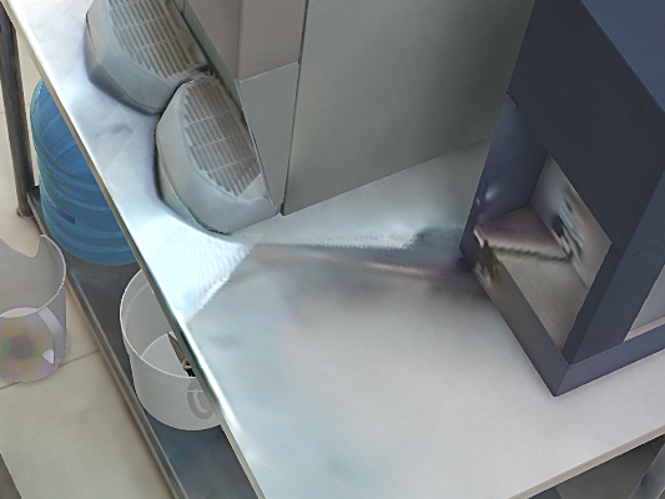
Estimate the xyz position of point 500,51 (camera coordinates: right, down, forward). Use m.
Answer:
(0.227, -0.266, 2.026)

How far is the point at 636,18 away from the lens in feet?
5.183

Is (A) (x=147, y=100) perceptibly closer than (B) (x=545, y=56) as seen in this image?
No

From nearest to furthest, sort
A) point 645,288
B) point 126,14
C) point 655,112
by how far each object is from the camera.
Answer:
point 655,112 → point 645,288 → point 126,14

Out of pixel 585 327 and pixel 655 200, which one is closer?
pixel 655 200

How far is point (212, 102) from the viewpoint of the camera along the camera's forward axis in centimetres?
212.0

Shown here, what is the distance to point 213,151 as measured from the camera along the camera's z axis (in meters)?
2.075

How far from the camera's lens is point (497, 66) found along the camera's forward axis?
205.3 cm

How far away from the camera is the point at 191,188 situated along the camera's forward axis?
2.074 m

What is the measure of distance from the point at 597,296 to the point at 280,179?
47.2cm

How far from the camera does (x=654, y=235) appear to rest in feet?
5.514

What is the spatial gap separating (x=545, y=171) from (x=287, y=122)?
1.137 ft

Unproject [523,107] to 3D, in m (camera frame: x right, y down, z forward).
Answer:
(0.226, -0.167, 1.780)

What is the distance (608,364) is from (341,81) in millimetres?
514

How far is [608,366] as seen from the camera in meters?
1.984

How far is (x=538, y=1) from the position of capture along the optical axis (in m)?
1.662

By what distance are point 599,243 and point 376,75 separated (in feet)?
1.168
